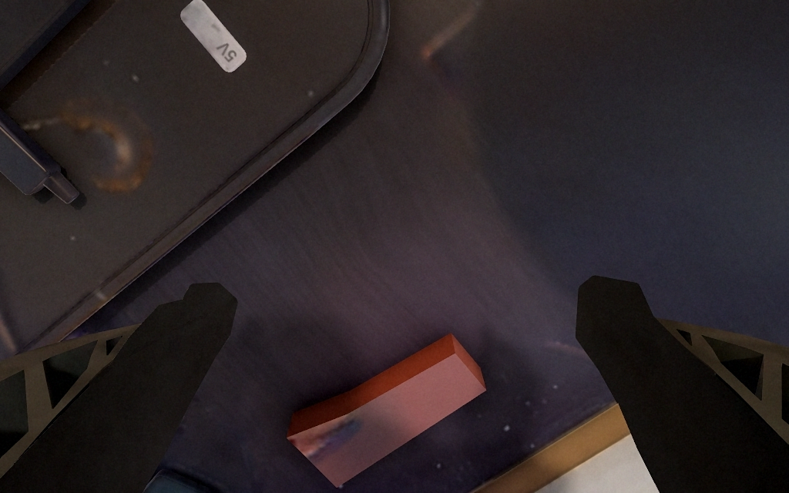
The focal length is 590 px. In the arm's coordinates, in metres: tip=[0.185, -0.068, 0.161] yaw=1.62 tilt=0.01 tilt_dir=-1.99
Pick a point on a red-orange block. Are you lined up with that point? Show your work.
Red-orange block: pixel (346, 424)
Spot straight below the gripper: (391, 207)
Gap right in the picture: about -0.018 m
Gap up in the picture: about -0.075 m
Picture right, in the arm's axes = (cos(yaw), sin(yaw)) = (cos(1.62), sin(1.62)) = (-0.049, 0.999)
Picture up, in the arm's axes = (-sin(yaw), cos(yaw)) = (-0.999, -0.049)
Move = gap right * picture right + gap up * picture up = -0.018 * (-0.049, 0.999) + (-0.075) * (-0.999, -0.049) = (0.076, -0.014) m
New position = tip + move = (0.185, -0.068) + (0.076, -0.014) = (0.261, -0.082) m
Distance to move = sqrt(0.076^2 + (-0.014)^2) = 0.077 m
Lined up (within 0.02 m)? 0.077 >= 0.02, so no
